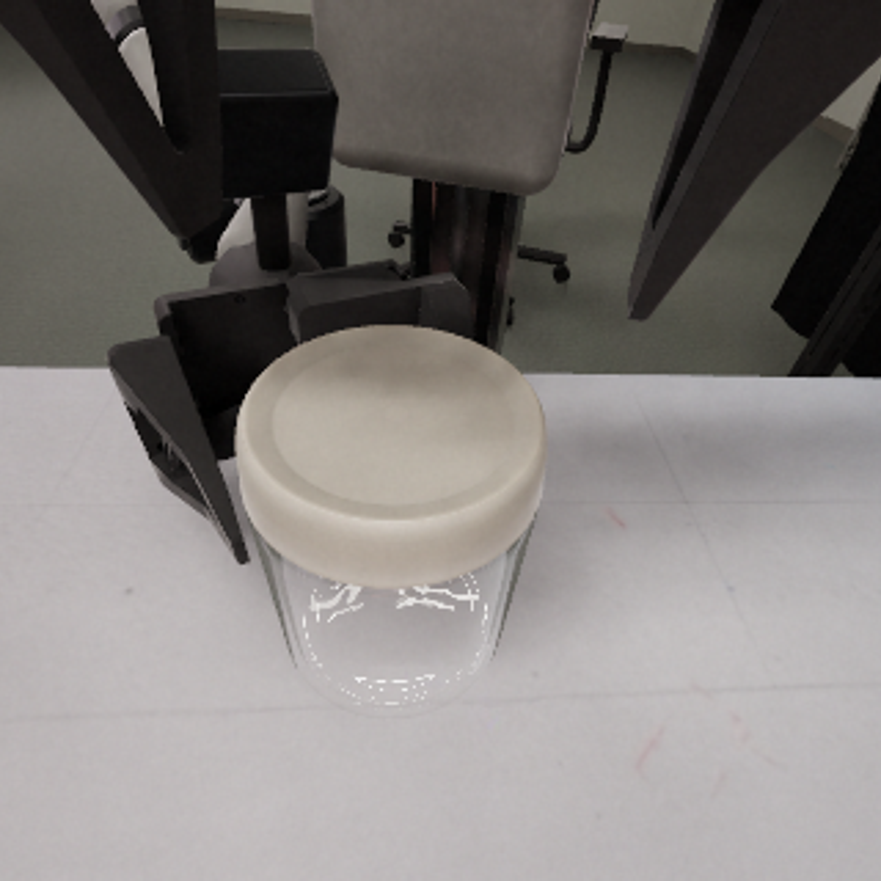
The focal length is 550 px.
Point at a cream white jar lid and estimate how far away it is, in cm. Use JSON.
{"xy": [439, 430], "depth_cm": 14.0}
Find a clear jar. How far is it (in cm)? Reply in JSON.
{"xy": [400, 653], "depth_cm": 14.9}
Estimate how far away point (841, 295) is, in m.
1.186
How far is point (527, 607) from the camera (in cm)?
22.5
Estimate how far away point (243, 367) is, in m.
0.237
